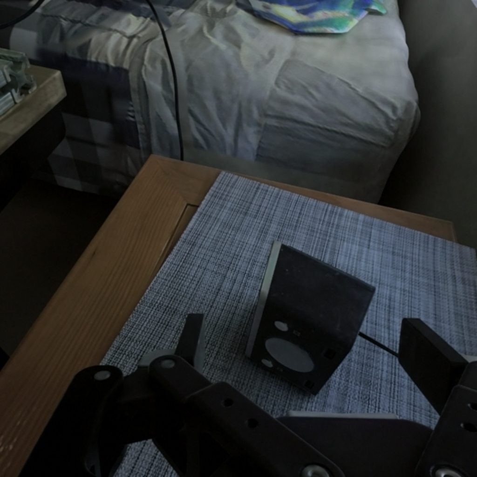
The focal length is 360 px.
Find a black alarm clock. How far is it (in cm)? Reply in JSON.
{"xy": [292, 311], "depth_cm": 24.0}
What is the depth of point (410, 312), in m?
0.363
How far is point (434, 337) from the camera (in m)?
0.135
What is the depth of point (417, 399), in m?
0.306
